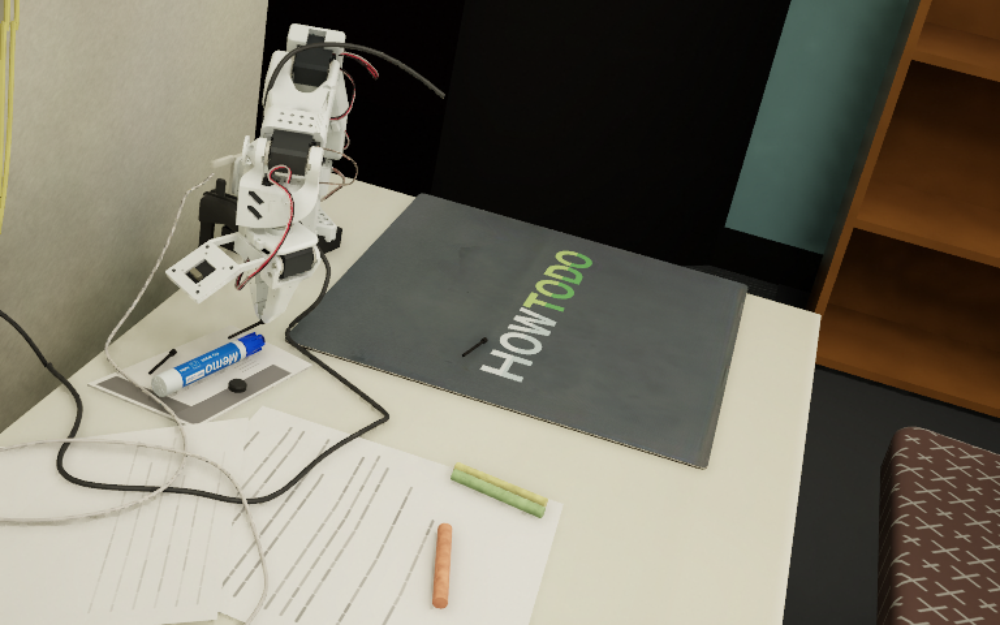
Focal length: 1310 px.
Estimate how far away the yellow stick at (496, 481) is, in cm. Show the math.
Physical size ≈ 8.1 cm
Edges: (454, 465), (546, 502)
Size in the image = sqrt((546 - 454)^2 + (502 - 465)^2) = 99 px
Depth = focal length * physical size / size in the image = 1310 * 8.1 / 99 = 107.2 cm
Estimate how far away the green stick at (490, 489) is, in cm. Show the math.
Physical size ≈ 8.1 cm
Edges: (452, 473), (544, 513)
Size in the image = sqrt((544 - 452)^2 + (513 - 473)^2) = 100 px
Depth = focal length * physical size / size in the image = 1310 * 8.1 / 100 = 106.1 cm
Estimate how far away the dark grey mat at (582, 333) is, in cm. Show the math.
Physical size ≈ 39.7 cm
Edges: (354, 264), (727, 378)
Size in the image = sqrt((727 - 354)^2 + (378 - 264)^2) = 390 px
Depth = focal length * physical size / size in the image = 1310 * 39.7 / 390 = 133.4 cm
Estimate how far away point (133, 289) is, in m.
1.425
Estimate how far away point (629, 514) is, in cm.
105.8
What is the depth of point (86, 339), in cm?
135.2
